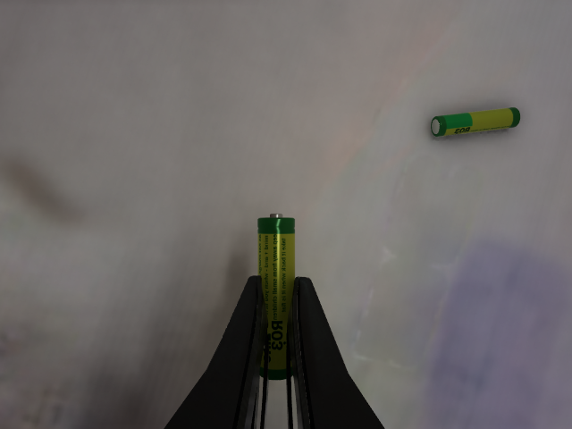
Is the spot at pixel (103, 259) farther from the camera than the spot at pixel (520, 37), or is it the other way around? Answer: spot at pixel (520, 37)
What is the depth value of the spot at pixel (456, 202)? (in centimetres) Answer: 20.2
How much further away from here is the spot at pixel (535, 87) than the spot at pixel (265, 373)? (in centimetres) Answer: 11.2
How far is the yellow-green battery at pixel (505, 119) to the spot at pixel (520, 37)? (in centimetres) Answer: 5.2
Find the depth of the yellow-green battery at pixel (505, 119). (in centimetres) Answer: 19.7
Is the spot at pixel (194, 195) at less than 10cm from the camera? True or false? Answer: False.
